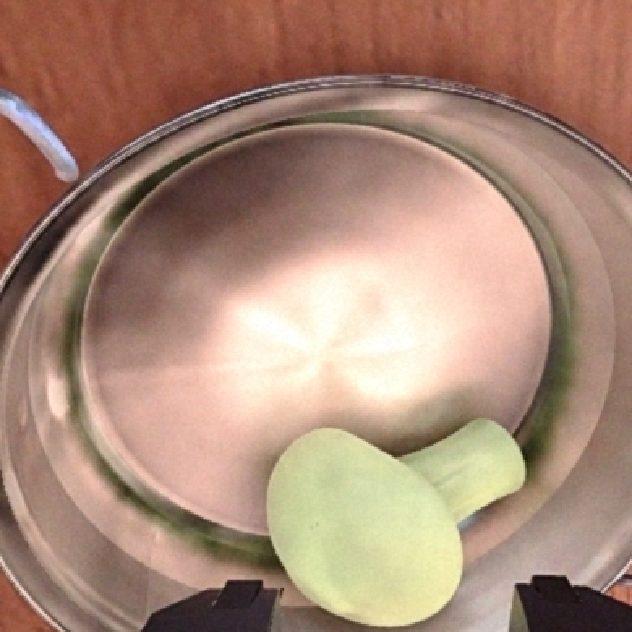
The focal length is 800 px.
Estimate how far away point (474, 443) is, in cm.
13.3
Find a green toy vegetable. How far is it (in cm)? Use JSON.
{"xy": [324, 532], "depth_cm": 11.7}
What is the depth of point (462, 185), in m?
0.12
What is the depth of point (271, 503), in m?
0.13
